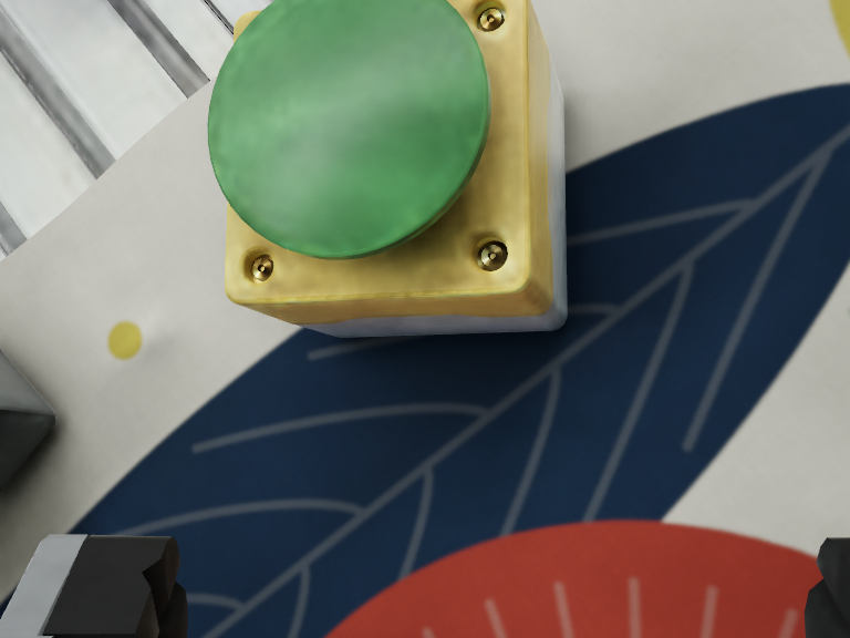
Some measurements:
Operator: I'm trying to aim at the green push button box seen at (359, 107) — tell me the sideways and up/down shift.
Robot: 2.2 cm to the left; 2.8 cm up
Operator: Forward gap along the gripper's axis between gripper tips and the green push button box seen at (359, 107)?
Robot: About 9.8 cm
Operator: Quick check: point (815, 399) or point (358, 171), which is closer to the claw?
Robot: Point (358, 171)
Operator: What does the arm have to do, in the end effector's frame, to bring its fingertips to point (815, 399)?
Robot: 8.9 cm to the right; 5.2 cm down; 11.6 cm forward
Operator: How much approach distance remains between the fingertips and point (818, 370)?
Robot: About 12.0 cm
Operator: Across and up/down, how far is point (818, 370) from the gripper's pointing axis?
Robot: 9.0 cm to the right; 4.6 cm down
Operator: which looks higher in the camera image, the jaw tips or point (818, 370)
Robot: Point (818, 370)
